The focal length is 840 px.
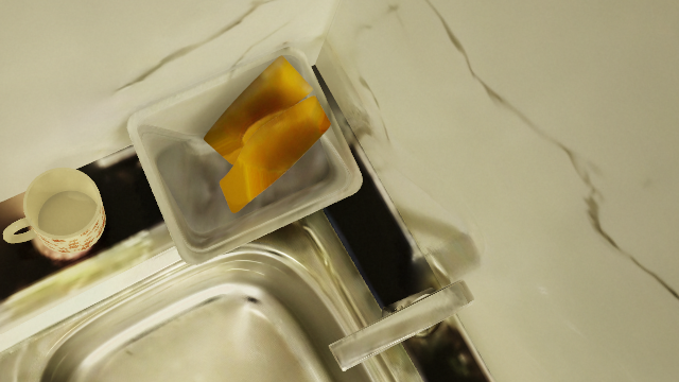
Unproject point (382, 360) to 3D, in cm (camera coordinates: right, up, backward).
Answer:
(5.1, -20.1, -100.5)

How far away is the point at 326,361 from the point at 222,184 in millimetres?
297

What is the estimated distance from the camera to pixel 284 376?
1.16 meters

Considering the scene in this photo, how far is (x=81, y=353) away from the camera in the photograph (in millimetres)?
1045

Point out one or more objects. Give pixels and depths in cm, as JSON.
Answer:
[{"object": "tap spout", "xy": [389, 328], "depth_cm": 77.3}, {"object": "cream mug", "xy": [63, 212], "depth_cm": 97.6}]

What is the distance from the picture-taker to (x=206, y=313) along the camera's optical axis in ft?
3.80

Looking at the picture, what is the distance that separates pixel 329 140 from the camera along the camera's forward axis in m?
0.99

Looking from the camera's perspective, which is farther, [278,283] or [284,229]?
[278,283]

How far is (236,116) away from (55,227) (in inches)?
9.57

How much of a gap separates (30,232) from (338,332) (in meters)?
0.38

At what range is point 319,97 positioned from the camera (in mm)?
954

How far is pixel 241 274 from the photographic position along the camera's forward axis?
110.8 cm

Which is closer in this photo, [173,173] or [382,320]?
[382,320]

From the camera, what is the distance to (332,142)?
38.35 inches

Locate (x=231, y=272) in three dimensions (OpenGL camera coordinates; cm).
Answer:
(-14.0, -10.5, -109.4)

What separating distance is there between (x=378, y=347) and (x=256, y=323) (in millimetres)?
433

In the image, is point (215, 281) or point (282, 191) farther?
point (215, 281)

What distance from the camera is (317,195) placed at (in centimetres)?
94.9
